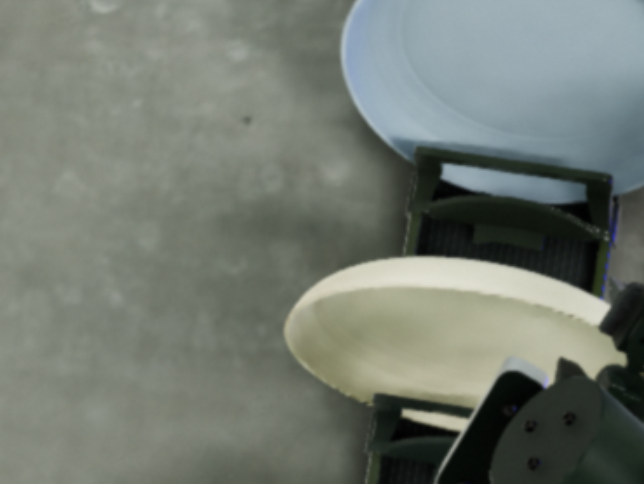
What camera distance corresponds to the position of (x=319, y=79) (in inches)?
67.53

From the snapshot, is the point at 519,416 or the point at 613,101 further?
the point at 613,101

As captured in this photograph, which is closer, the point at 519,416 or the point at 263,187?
the point at 519,416

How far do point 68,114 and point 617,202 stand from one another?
31.0 cm

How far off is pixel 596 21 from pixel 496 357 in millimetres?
182

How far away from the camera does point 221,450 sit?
168.9 centimetres

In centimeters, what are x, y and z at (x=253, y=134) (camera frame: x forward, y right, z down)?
(171.4, -3.8, -5.9)

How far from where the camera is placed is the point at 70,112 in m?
1.726

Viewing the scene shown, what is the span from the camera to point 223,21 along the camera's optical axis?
1.726 meters

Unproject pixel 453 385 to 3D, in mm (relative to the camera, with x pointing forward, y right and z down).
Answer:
(1657, 70, 77)

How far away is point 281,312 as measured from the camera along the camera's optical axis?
1.697 metres

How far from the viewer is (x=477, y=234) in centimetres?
167.6

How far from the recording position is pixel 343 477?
1680 mm

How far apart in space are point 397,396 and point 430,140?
0.154m

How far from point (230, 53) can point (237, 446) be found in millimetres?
219

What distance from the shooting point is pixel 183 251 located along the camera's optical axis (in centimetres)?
170.8
